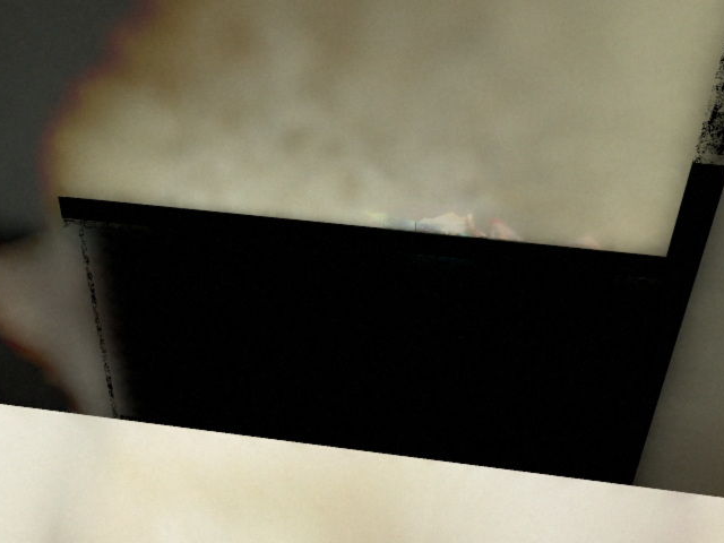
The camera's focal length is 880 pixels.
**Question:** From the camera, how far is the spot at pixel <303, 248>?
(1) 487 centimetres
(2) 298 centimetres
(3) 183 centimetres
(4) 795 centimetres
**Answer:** (2) 298 centimetres

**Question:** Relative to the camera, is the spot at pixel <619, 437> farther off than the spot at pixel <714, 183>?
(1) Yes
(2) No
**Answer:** (1) Yes

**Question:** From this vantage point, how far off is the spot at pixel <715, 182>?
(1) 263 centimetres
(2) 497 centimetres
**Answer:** (1) 263 centimetres

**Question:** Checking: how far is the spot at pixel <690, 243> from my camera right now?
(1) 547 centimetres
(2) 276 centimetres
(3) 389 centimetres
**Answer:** (2) 276 centimetres

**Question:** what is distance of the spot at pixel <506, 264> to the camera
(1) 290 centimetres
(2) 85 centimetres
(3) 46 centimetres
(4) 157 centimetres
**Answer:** (1) 290 centimetres

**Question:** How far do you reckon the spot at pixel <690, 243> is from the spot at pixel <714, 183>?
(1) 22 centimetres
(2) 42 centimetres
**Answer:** (1) 22 centimetres

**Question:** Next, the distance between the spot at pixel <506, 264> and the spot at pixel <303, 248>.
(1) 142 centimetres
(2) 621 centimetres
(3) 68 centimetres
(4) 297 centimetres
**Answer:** (3) 68 centimetres

